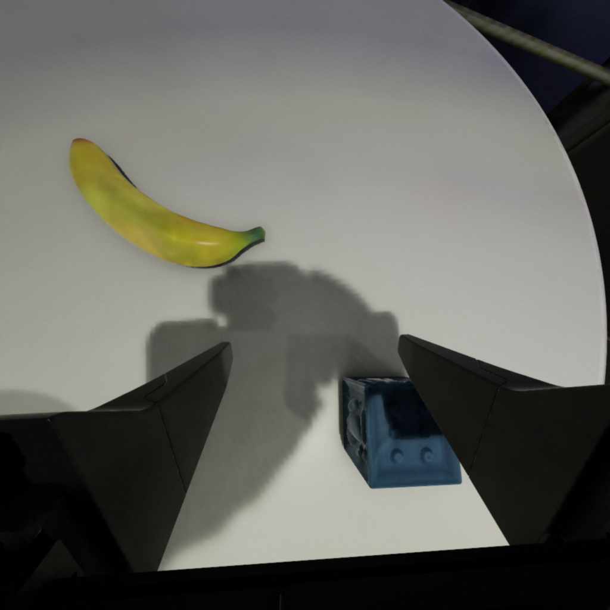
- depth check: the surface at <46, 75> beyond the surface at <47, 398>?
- yes
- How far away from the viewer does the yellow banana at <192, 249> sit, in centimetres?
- about 16.5 cm
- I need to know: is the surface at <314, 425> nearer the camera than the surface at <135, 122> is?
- yes
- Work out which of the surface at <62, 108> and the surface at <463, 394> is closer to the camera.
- the surface at <463, 394>
